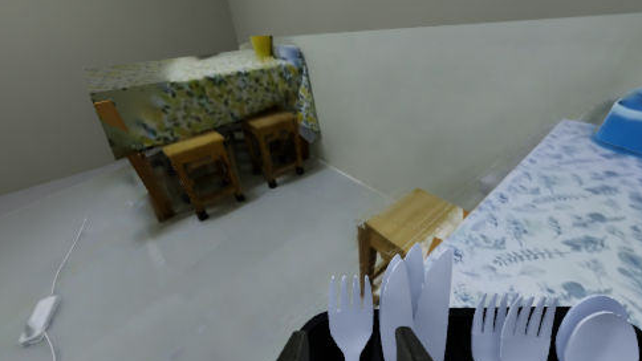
In the camera picture, the jaws need to travel toward the white fork near (488, 347) by going down.
The left/right displacement of the white fork near (488, 347) relative to the tool tip is 3.0 inches right.
Weighing point (529, 360) against the white spoon near (598, 339), the one closer to the hand is point (529, 360).
The lateral move that lines the hand up with point (490, 228) is 8.5 inches right.
